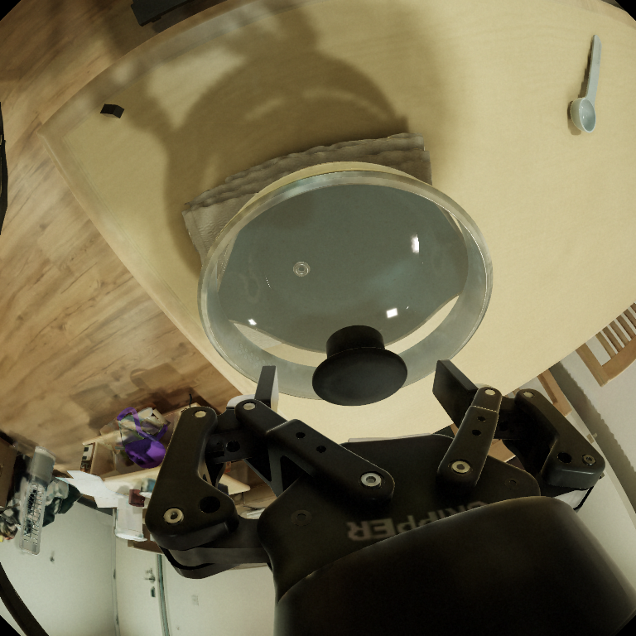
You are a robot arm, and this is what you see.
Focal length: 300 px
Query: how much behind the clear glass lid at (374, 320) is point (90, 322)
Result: Approx. 901 mm
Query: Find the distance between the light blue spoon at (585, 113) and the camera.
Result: Approx. 188 mm
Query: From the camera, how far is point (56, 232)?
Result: Approx. 792 mm
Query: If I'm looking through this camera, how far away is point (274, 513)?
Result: Approx. 63 mm
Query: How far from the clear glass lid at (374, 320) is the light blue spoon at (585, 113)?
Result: Approx. 367 mm
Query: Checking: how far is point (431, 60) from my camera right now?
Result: Approx. 163 mm
